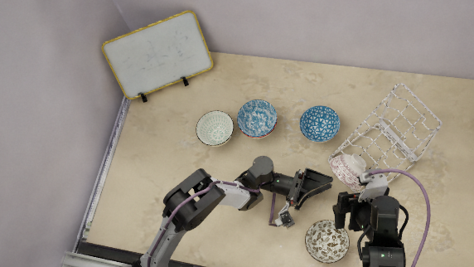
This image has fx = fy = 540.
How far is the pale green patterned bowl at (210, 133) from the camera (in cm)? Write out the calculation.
Real size ≈ 11.0 cm
Edge pixels: (198, 120), (231, 136)
Apparent size = √((231 - 198)² + (136 - 120)²) = 37 px
Distance = focal length × real size / apparent size = 540 × 11.0 / 37 = 160.5 cm
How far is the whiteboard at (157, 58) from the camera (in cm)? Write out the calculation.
Real size ≈ 30.7 cm
Edge pixels: (115, 75), (205, 41)
Apparent size = √((205 - 115)² + (75 - 41)²) = 96 px
Distance = focal length × real size / apparent size = 540 × 30.7 / 96 = 172.7 cm
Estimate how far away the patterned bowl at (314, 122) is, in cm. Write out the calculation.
Real size ≈ 11.7 cm
Edge pixels: (305, 137), (333, 110)
Apparent size = √((333 - 305)² + (137 - 110)²) = 39 px
Distance = focal length × real size / apparent size = 540 × 11.7 / 39 = 162.0 cm
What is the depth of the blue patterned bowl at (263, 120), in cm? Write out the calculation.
Real size ≈ 11.9 cm
Edge pixels: (237, 118), (276, 118)
Apparent size = 276 - 237 = 39 px
Distance = focal length × real size / apparent size = 540 × 11.9 / 39 = 164.8 cm
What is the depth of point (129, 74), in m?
1.73
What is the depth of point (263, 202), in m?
1.58
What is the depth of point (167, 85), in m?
1.78
